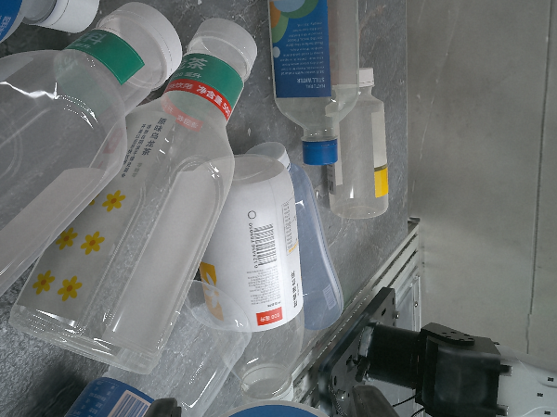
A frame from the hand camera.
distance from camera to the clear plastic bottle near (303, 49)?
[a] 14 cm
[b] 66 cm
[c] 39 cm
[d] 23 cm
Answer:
c
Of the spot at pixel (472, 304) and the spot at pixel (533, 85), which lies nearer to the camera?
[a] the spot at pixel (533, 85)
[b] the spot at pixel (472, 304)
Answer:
a
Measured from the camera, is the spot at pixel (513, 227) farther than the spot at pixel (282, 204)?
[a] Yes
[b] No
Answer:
a
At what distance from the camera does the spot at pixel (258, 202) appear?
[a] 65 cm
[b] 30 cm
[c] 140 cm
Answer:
b
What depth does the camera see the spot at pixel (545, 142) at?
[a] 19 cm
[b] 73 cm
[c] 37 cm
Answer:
b
